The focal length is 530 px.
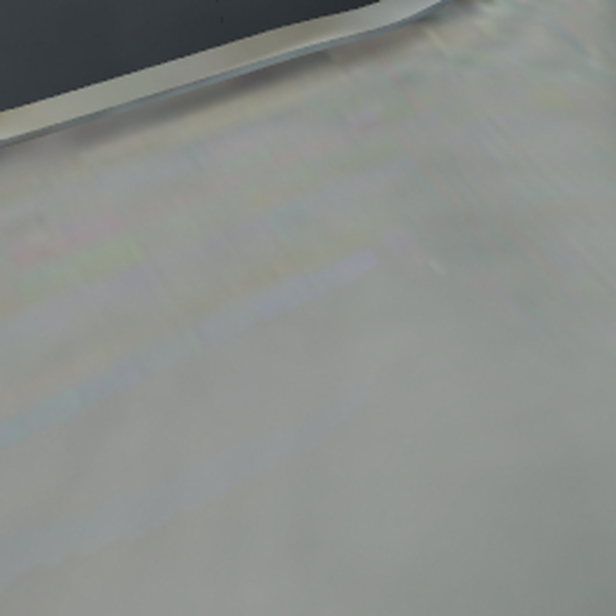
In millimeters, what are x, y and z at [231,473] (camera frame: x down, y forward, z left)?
(35, 106, 16)

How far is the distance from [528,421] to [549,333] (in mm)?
23

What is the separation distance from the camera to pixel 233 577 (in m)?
0.095

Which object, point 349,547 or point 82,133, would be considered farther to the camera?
point 82,133

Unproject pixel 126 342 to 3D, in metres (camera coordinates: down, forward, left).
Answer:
(0.010, 0.126, 0.041)

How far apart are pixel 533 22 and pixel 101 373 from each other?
15.4 centimetres

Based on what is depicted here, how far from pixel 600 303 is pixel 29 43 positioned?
790mm

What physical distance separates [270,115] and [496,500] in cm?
11.9

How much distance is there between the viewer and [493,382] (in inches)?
4.47

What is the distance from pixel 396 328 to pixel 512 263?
3.5cm

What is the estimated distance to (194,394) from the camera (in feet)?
0.385

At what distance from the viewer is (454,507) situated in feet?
0.323

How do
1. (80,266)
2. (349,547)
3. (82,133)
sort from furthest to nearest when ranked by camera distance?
(82,133)
(80,266)
(349,547)

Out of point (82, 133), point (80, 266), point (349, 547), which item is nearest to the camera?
point (349, 547)

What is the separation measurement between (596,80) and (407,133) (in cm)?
5.3

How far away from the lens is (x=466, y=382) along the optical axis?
4.49 inches

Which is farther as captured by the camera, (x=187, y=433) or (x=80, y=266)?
(x=80, y=266)

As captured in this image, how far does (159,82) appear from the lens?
0.166 meters

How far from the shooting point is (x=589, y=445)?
0.103m

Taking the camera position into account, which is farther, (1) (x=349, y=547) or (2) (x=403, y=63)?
(2) (x=403, y=63)

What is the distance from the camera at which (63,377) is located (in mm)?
122

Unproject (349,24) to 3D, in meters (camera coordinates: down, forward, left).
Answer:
(-0.083, 0.176, -0.014)

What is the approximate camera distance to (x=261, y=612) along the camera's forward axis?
91 millimetres
